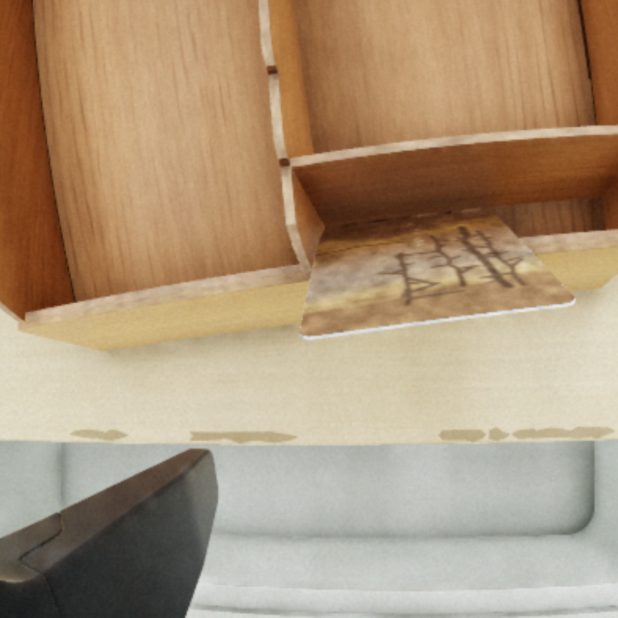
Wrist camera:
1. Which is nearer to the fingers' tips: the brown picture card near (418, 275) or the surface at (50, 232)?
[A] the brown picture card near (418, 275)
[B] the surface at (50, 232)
[A]
